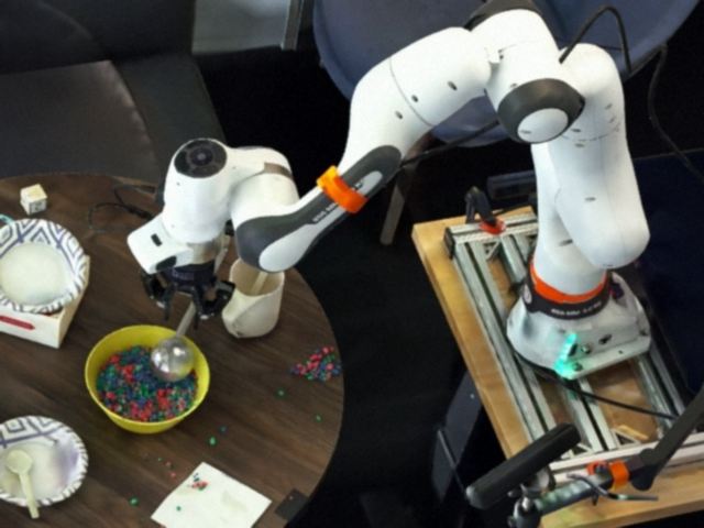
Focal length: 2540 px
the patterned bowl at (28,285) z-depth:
3.70m
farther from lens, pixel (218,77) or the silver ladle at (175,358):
Pixel (218,77)
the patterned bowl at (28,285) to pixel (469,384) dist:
1.44m
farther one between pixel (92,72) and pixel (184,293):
Pixel (92,72)
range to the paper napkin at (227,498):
3.56m
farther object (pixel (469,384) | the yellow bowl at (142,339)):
Pixel (469,384)
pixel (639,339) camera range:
3.93m
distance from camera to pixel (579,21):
5.28m
